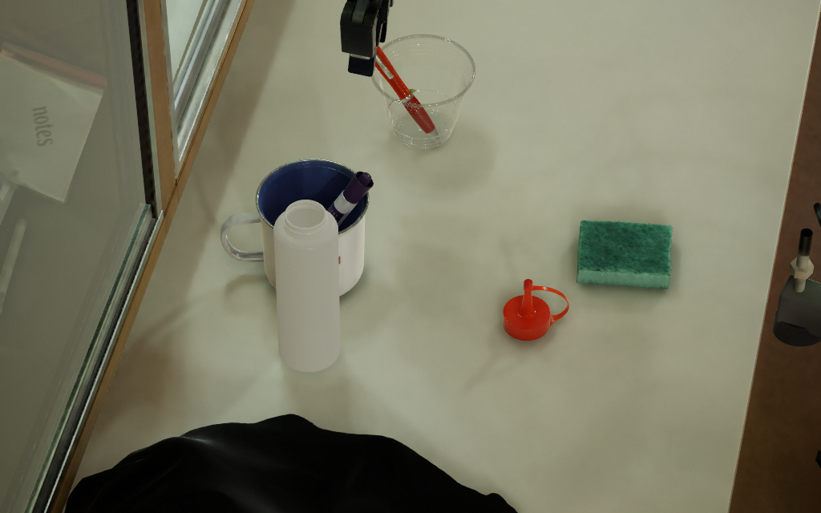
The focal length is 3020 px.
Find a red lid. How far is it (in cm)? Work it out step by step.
Location: (517, 312)
Edge pixels: (512, 337), (552, 288)
Apparent size = sqrt((552 - 512)**2 + (337 - 288)**2) = 63 px
Actual size ~ 5.5 cm
Distance from the camera = focal length * actual size / apparent size = 3020 * 5.5 / 63 = 263.7 cm
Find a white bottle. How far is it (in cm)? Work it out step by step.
Location: (300, 328)
Edge pixels: (275, 286), (338, 285)
Apparent size = sqrt((338 - 275)**2 + (286 - 285)**2) = 63 px
Actual size ~ 5.2 cm
Distance from the camera = focal length * actual size / apparent size = 3020 * 5.2 / 63 = 249.3 cm
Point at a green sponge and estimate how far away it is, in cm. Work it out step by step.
Location: (627, 266)
Edge pixels: (578, 250), (670, 256)
Apparent size = sqrt((670 - 578)**2 + (256 - 250)**2) = 92 px
Actual size ~ 8.0 cm
Distance from the camera = focal length * actual size / apparent size = 3020 * 8.0 / 92 = 262.6 cm
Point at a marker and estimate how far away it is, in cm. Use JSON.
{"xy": [342, 211], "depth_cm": 258.7}
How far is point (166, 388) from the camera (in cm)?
255.2
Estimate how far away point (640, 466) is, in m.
2.496
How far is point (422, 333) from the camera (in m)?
2.597
